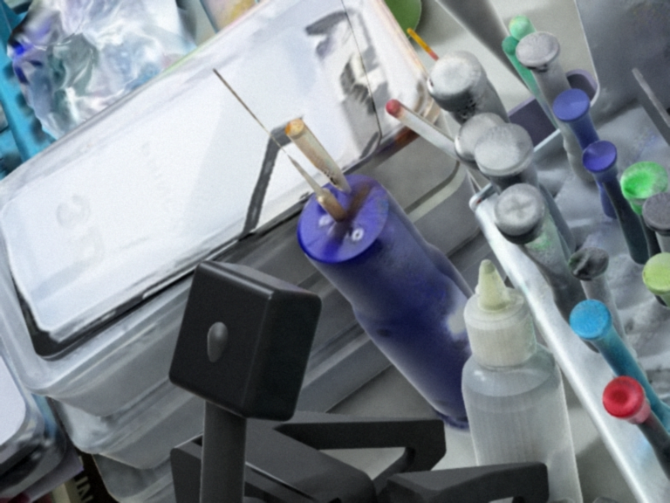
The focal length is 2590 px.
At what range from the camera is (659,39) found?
0.89 metres

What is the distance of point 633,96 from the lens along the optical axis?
0.91 meters

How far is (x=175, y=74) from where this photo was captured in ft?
3.23

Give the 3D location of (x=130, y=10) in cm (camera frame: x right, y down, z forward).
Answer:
(-8.9, -10.5, 113.0)

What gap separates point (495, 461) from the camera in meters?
0.91

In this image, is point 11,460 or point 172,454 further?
point 11,460

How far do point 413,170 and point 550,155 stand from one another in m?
0.05

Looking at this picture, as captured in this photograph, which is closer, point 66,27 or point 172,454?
point 172,454

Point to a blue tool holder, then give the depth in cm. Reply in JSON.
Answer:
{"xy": [345, 245], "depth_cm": 89.2}

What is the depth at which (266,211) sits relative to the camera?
926 mm

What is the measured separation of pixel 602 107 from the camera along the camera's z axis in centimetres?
90.7

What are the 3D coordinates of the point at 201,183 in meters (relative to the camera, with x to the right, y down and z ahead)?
(-0.049, -0.025, 0.946)

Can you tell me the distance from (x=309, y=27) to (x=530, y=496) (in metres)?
0.20

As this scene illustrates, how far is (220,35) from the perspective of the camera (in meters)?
0.98

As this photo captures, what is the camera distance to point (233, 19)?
1.13 m

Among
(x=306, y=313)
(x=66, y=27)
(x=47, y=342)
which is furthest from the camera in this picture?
(x=66, y=27)

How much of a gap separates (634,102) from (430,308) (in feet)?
0.34

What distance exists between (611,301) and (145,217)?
0.21m
